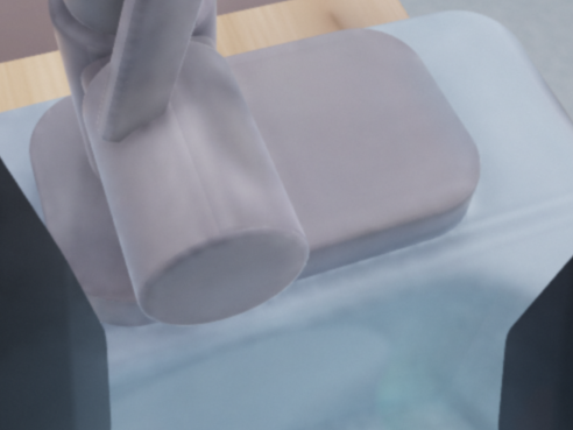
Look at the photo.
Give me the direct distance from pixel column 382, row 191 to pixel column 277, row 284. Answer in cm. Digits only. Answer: 4.8
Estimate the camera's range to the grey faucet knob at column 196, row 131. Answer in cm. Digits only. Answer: 10.8
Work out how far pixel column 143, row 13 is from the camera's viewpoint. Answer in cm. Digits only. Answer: 9.3
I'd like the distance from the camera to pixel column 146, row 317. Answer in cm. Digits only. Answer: 14.6
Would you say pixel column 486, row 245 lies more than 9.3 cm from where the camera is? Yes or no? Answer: yes
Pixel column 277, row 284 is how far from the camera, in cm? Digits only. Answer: 11.7
